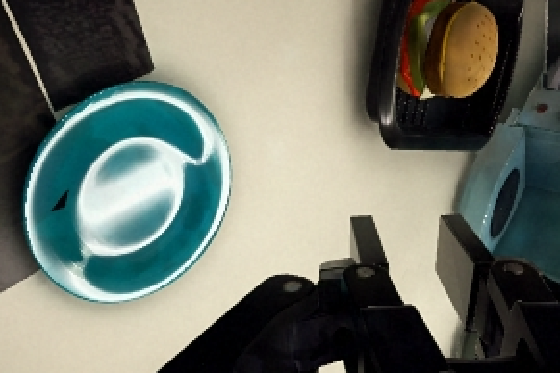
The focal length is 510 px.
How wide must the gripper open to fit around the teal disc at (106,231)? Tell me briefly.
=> The real-world width of the teal disc at (106,231) is close to 10.5 centimetres.
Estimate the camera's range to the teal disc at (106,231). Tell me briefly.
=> The distance from the camera to the teal disc at (106,231) is 23.6 centimetres.
